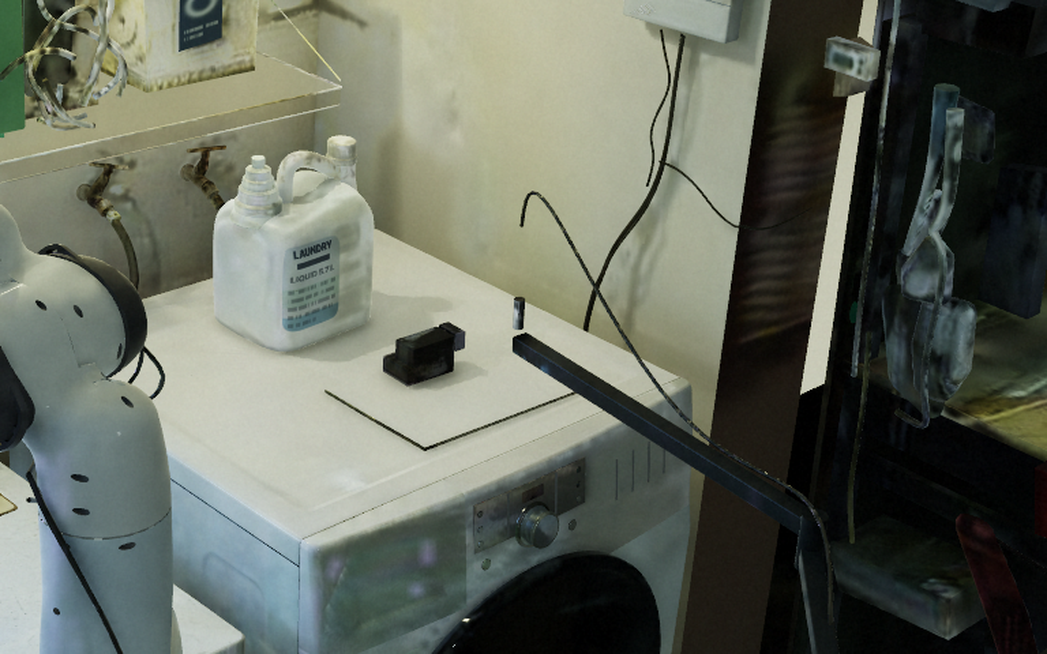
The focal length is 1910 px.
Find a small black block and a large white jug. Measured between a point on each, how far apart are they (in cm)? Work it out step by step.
Small black block: pixel (424, 352), depth ≈ 257.3 cm
Large white jug: pixel (311, 292), depth ≈ 262.5 cm
Difference in the image plane ≈ 17.8 cm
Depth difference = 262.5 − 257.3 = 5.2 cm
Straight-line distance = √(difference in the image plane² + depth difference²) = √(17.8² + 5.2²) = 18.5 cm
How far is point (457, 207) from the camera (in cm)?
305.9
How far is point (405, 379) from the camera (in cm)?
257.3
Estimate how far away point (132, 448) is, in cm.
153.9
